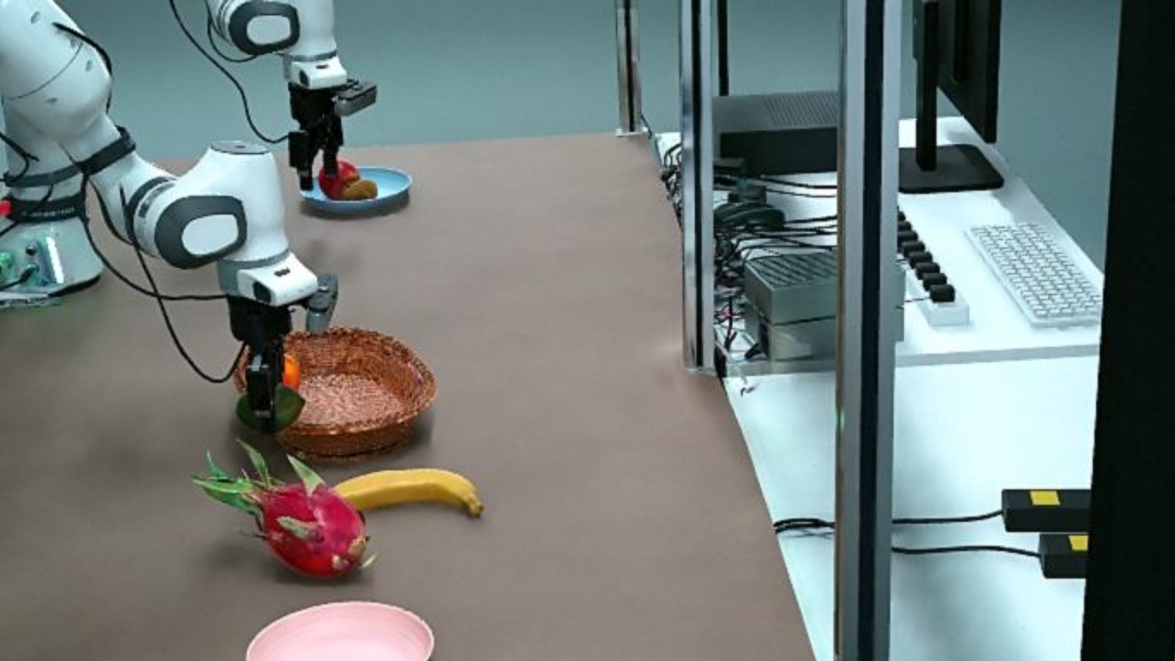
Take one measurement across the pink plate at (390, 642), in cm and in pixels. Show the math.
True size ≈ 19.5 cm
Edge pixels: (245, 655), (430, 655)
Size in the image = 430 - 245 = 185 px
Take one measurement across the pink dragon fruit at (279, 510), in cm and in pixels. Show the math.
True size ≈ 9.6 cm
Edge pixels: (261, 537), (310, 469)
Size in the image = √((310 - 261)² + (537 - 469)²) = 84 px
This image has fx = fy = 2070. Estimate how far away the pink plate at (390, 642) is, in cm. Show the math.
Distance from the camera = focal length × true size / size in the image = 2070 × 19.5 / 185 = 218.2 cm
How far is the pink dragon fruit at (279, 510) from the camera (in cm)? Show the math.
Distance from the camera = focal length × true size / size in the image = 2070 × 9.6 / 84 = 236.6 cm
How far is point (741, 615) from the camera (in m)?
2.28
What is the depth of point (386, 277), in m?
3.31
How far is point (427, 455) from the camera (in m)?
2.69
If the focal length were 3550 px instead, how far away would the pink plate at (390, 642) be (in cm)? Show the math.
Distance from the camera = focal length × true size / size in the image = 3550 × 19.5 / 185 = 374.2 cm
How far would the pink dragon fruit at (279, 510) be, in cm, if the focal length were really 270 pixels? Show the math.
Distance from the camera = focal length × true size / size in the image = 270 × 9.6 / 84 = 30.9 cm
